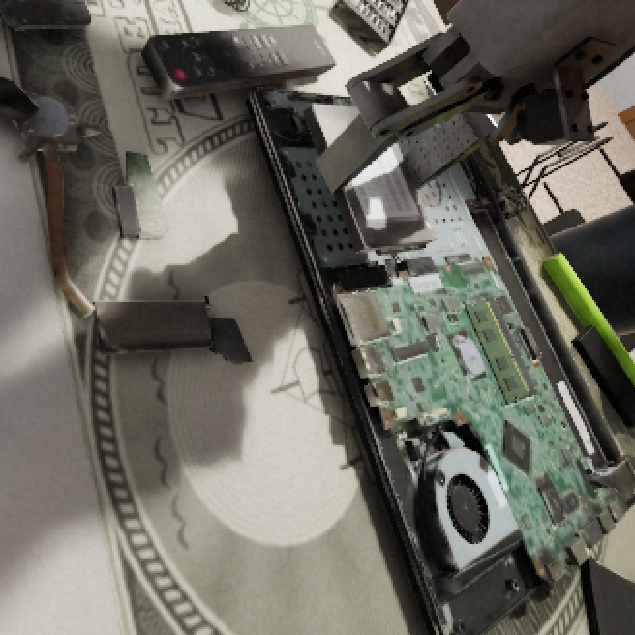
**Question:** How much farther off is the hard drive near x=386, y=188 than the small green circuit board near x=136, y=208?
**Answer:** 7.1 centimeters

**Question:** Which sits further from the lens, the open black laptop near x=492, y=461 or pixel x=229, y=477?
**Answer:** The open black laptop near x=492, y=461

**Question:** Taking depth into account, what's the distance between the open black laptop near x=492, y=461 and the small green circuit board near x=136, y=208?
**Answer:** 26.9 centimeters

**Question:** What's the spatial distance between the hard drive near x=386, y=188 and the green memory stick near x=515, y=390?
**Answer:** 17.2 centimeters

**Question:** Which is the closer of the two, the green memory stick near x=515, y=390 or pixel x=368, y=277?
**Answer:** Pixel x=368, y=277

